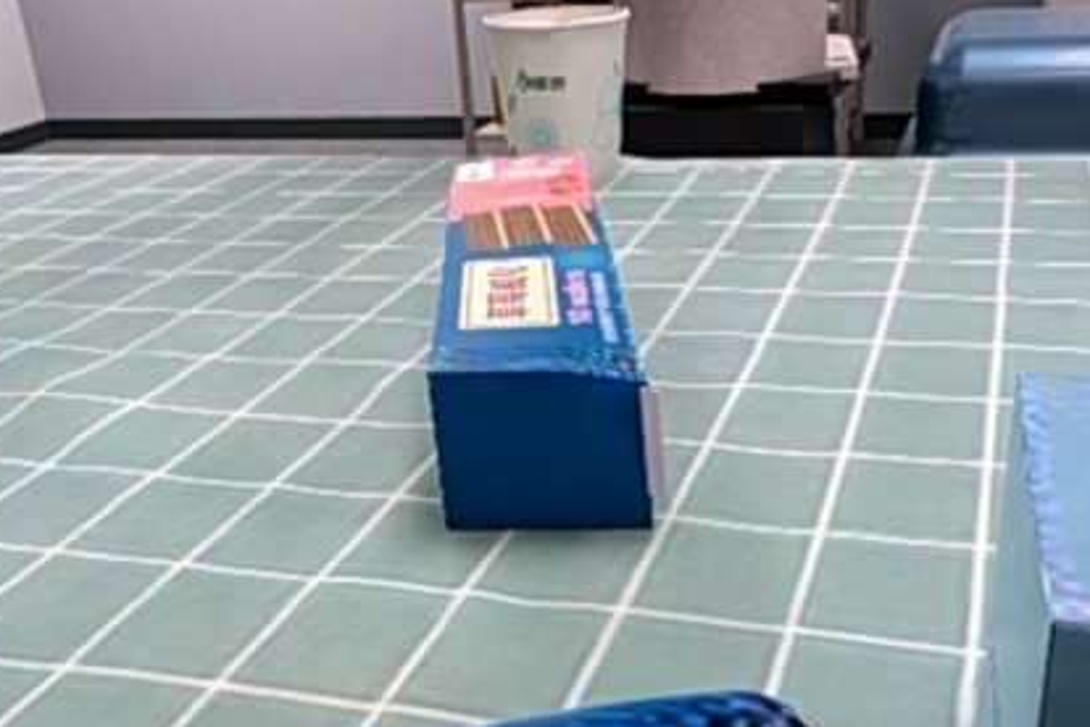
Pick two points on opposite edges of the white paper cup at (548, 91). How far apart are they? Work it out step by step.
Actual span ≈ 6.1 cm
Edges: (497, 88), (620, 96)
Span in pixels = √((620 - 497)² + (96 - 88)²) = 123 px
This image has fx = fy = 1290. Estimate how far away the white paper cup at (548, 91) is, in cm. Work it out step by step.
Distance = focal length · actual span / span in pixels = 1290 · 6.1 / 123 = 64.0 cm
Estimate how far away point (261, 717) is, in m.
0.27
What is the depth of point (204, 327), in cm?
49.7
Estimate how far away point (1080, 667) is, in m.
0.13
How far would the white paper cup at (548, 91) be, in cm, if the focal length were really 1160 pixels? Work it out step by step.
Distance = focal length · actual span / span in pixels = 1160 · 6.1 / 123 = 57.5 cm
